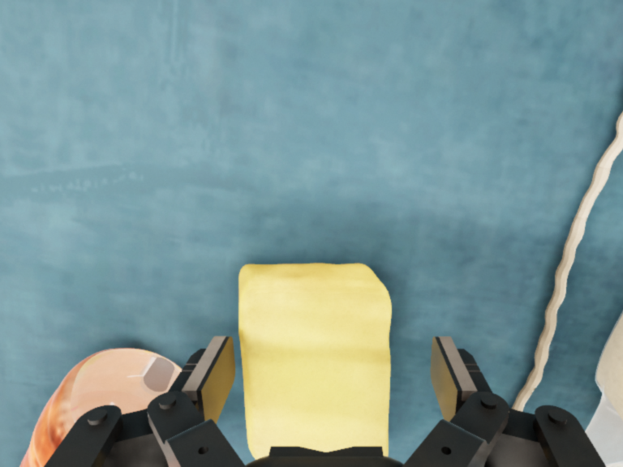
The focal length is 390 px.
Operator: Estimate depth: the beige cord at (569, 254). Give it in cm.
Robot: It's roughly 17.9 cm from the lens.
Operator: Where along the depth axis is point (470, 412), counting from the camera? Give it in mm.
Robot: Point (470, 412) sits about 115 mm away.
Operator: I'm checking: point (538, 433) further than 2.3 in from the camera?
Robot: Yes
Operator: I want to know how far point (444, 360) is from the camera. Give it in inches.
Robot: It's about 5.6 in away.
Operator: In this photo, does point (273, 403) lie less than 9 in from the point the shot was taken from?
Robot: Yes
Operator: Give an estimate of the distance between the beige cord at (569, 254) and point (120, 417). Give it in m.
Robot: About 0.195 m apart.
